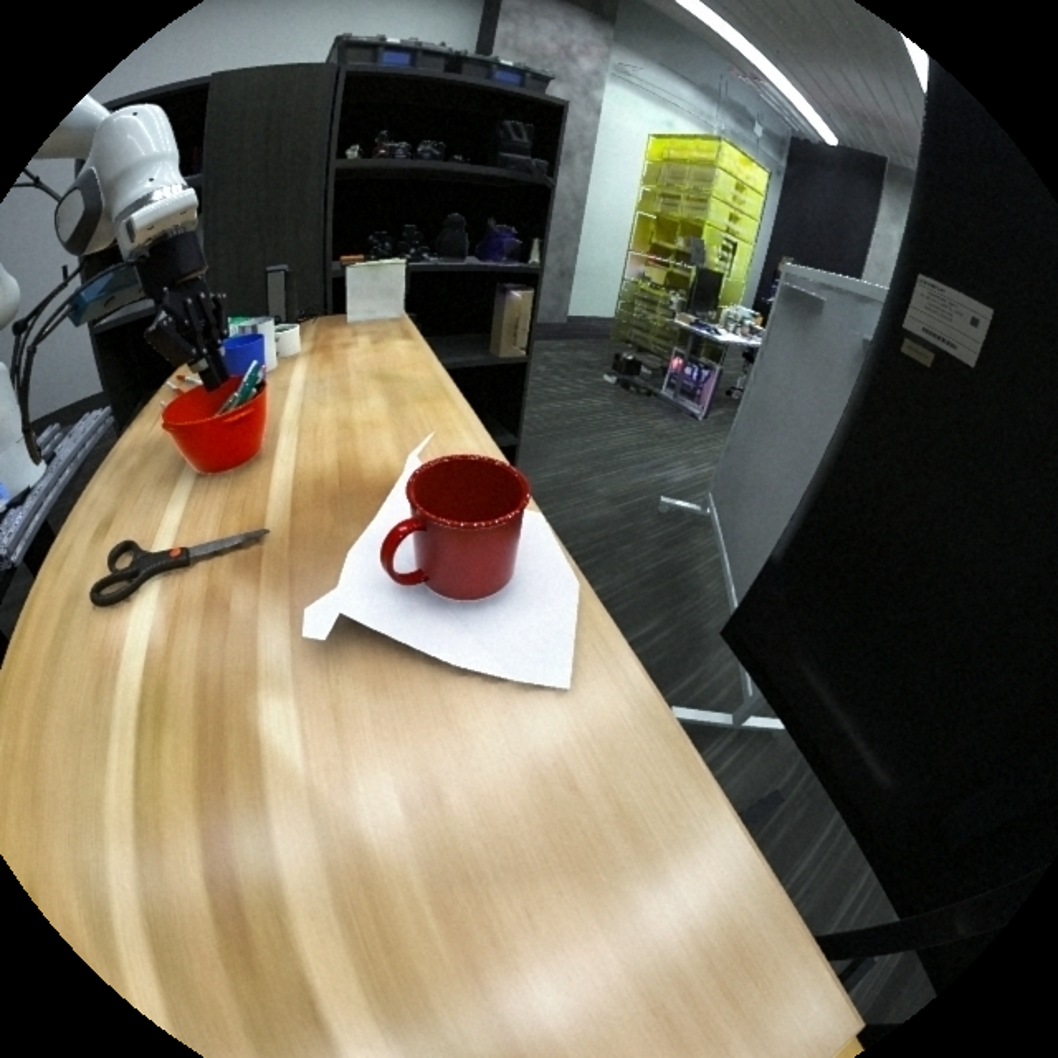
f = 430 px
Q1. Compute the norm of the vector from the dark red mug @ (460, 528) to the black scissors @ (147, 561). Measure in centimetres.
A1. 30.4 centimetres.

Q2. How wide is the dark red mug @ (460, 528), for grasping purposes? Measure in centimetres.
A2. 8.0 centimetres.

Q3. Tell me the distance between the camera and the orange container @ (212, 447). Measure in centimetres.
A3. 36.9 centimetres.

